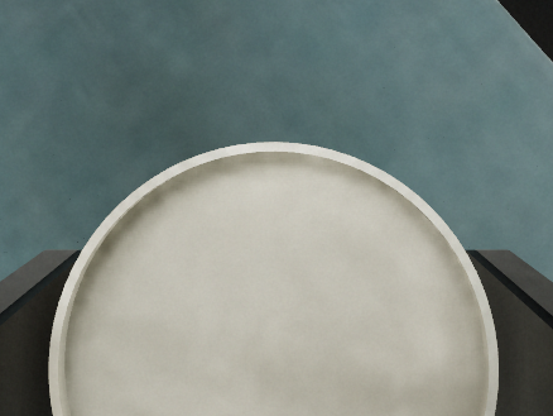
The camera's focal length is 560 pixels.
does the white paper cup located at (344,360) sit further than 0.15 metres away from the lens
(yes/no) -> no
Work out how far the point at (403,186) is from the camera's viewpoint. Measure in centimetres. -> roughly 6.6 centimetres
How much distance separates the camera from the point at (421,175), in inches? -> roughly 7.9 inches
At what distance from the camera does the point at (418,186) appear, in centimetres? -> roughly 20.1 centimetres
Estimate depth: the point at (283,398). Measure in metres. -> roughly 0.068 metres
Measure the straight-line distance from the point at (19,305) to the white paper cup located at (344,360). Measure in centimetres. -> roughly 3.9 centimetres
